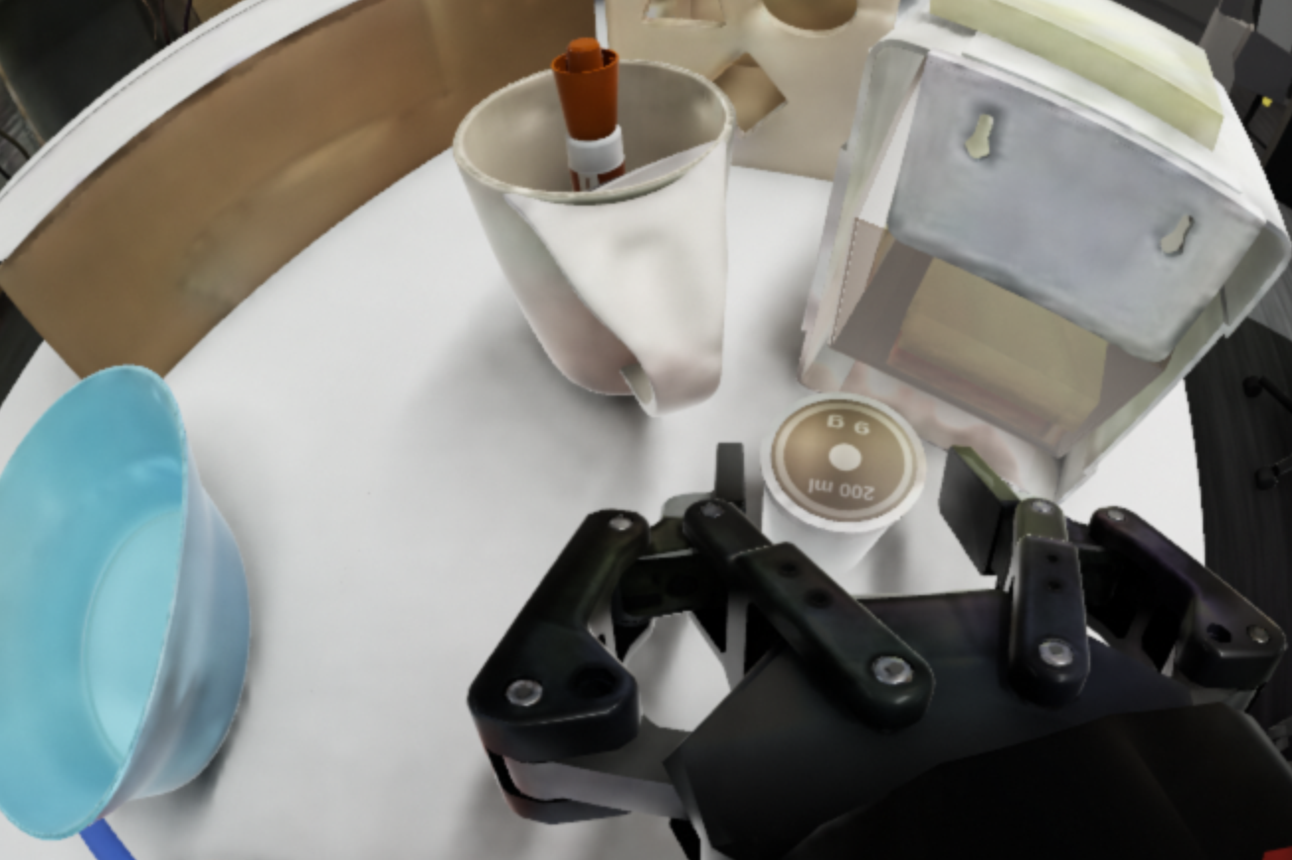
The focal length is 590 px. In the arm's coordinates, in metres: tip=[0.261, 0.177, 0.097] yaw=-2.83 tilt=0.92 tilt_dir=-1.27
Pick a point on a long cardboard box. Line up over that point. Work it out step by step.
Long cardboard box: pixel (372, 48)
Spot straight below the gripper: (823, 513)
Gap right in the image ≈ -0.230 m
Gap up in the image ≈ 0.213 m
Image right, in the arm's axes = (cos(yaw), sin(yaw)) = (cos(-2.83), sin(-2.83)) = (-0.952, -0.307)
Image up, in the arm's axes = (-sin(yaw), cos(yaw)) = (0.307, -0.952)
Move = gap right · image right + gap up · image up = -0.230 · (-0.952, -0.307) + 0.213 · (0.307, -0.952) = (0.284, -0.132) m
Goal = tip + move = (0.261, 0.177) + (0.284, -0.132) = (0.545, 0.045) m
Distance to move = √(0.284² + (-0.132)²) = 0.313 m
Lined up before the move (within 0.02 m)? 0.313 ≥ 0.02, so no
